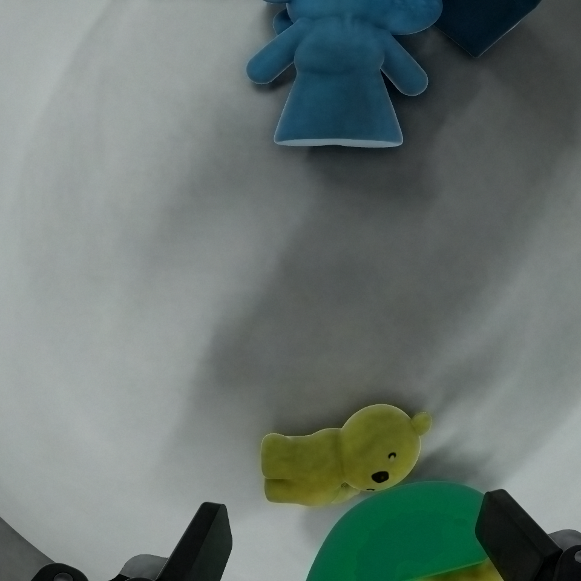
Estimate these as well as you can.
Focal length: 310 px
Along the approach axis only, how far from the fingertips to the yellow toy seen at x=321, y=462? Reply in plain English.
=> Still 38 mm.
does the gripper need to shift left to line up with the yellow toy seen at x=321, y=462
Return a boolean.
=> true
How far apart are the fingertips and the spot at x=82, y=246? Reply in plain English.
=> Approximately 179 mm.
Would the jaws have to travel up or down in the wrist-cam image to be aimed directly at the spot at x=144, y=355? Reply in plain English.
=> Go up.
